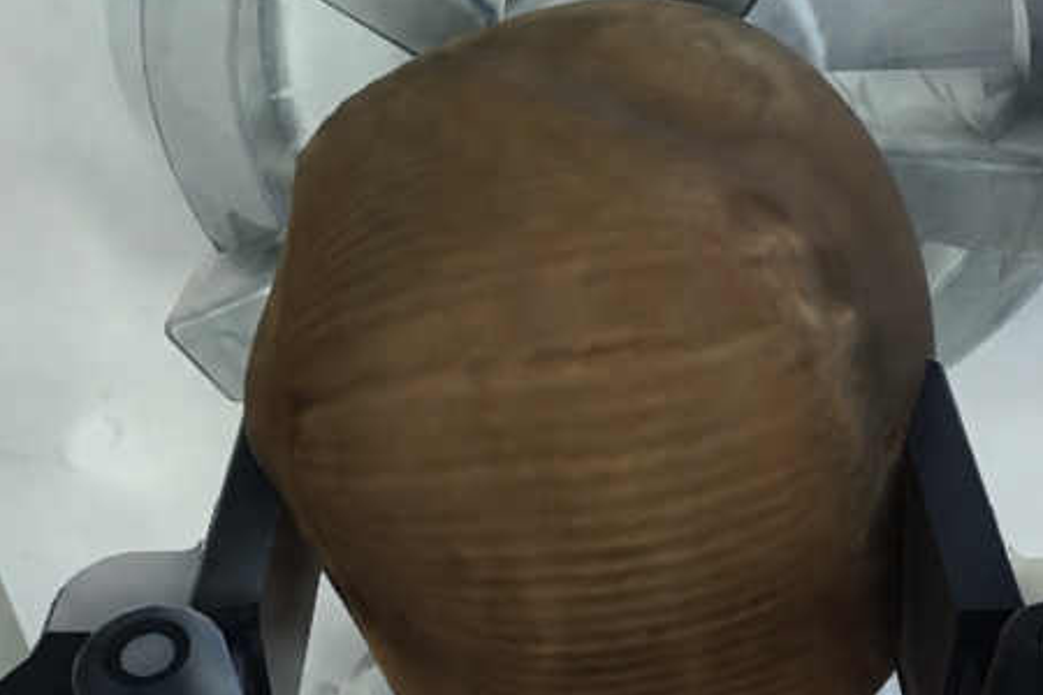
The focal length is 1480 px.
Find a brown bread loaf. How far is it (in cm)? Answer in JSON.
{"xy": [664, 540], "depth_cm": 12.2}
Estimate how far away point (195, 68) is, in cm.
19.9
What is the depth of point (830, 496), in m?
0.128
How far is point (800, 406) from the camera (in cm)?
12.3
